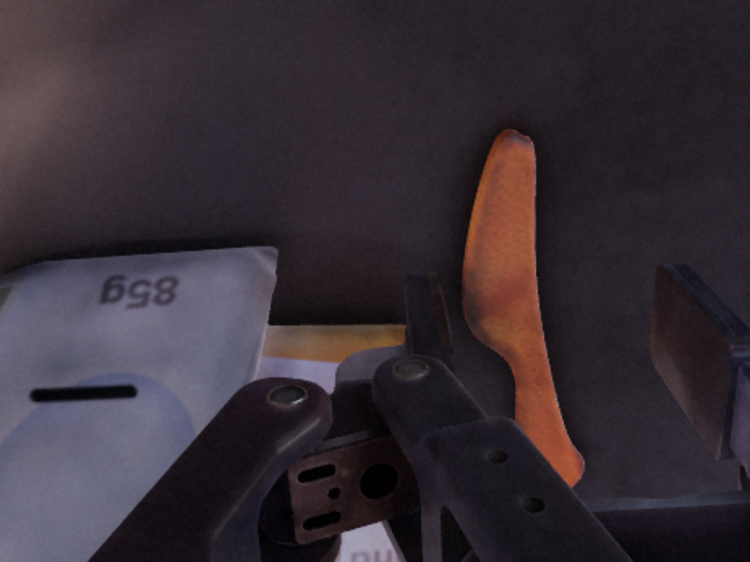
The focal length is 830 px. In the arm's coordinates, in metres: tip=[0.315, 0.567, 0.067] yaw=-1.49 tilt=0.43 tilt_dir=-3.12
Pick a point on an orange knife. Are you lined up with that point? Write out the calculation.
Orange knife: at (512, 300)
Spot straight below the gripper: (514, 156)
Offset right in the picture ≈ 0.004 m
Offset up in the picture ≈ -0.053 m
Picture right, in the arm's axes = (cos(yaw), sin(yaw)) = (cos(-1.49), sin(-1.49)) = (0.081, -0.997)
Picture up, in the arm's axes = (-sin(yaw), cos(yaw)) = (0.997, 0.081)
Move = offset right × picture right + offset up × picture up = 0.004 × (0.081, -0.997) + (-0.053) × (0.997, 0.081) = (-0.053, -0.008) m
Target = tip + move = (0.315, 0.567) + (-0.053, -0.008) = (0.262, 0.559) m
Length of the move = √((-0.053)² + (-0.008)²) = 0.054 m
Lined up (within 0.02 m)? 0.054 ≥ 0.02, so no
